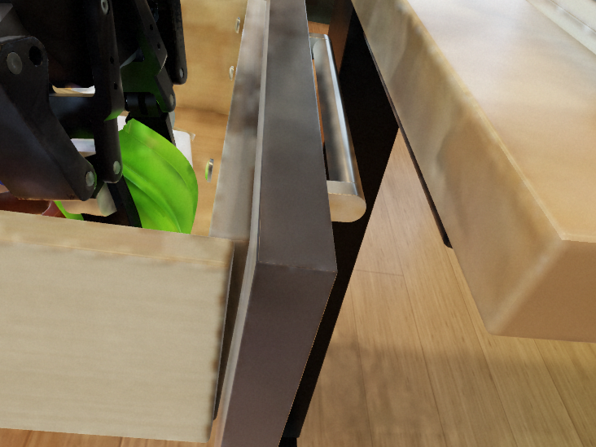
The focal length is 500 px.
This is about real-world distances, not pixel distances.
Euclidean distance point (141, 419) to point (113, 63)	5.3 inches
lens-to-point (353, 47) distance	12.8 inches
depth to point (372, 367)	38.4 inches
farther one between point (276, 317) and point (230, 437)	point (230, 437)
measured depth of point (141, 419)	7.6 inches
